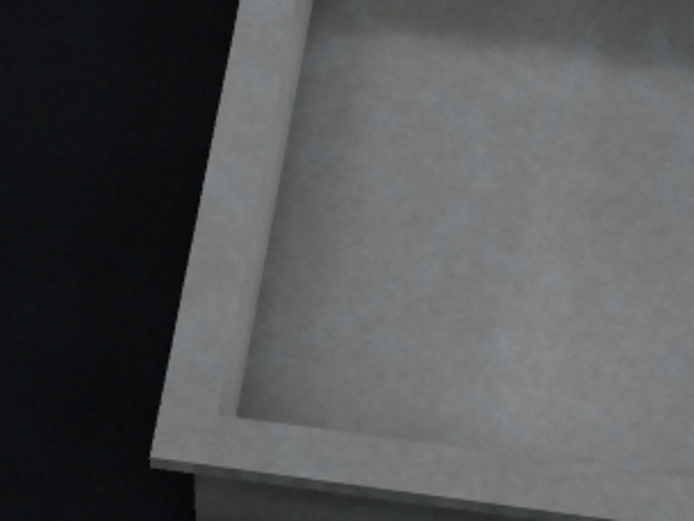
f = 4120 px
please estimate depth for the tub at x=406, y=328
(a) 3.5 metres (b) 0.8 metres (c) 1.6 metres
(c)

What distance is the spot at x=358, y=251 from the camera at?
(a) 3.2 metres (b) 1.7 metres
(b)

Along the viewing direction, how far away is the spot at x=494, y=383?
(a) 1.6 metres (b) 0.8 metres (c) 3.5 metres
(a)

How far is the spot at x=617, y=465 located from the tub at x=406, y=328? Round it.
0.1 metres

Quick one: depth of the spot at x=76, y=378?
(a) 3.0 metres (b) 5.6 metres (c) 0.9 metres (d) 1.6 metres
(d)

2.8 metres — is the spot at x=60, y=362 closer than that to the camera?
(a) Yes (b) No
(a)

The spot at x=146, y=144 is less than 0.8 metres from camera, true?
(a) No (b) Yes
(a)

